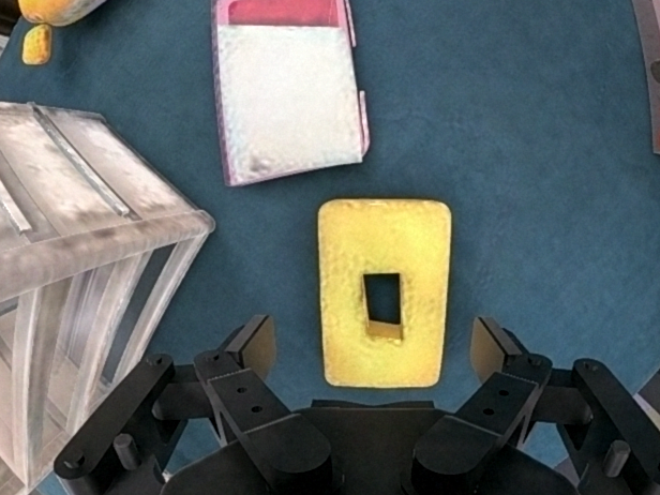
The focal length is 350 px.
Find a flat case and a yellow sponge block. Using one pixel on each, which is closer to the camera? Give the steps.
Flat case: pixel (276, 131), depth: about 17.3 cm
Yellow sponge block: pixel (348, 343), depth: about 19.8 cm
Compare the depths: 17.3 < 19.8
Closer to the camera: flat case
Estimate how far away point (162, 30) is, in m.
0.178
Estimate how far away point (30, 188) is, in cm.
9.6
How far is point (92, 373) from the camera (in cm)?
16.4
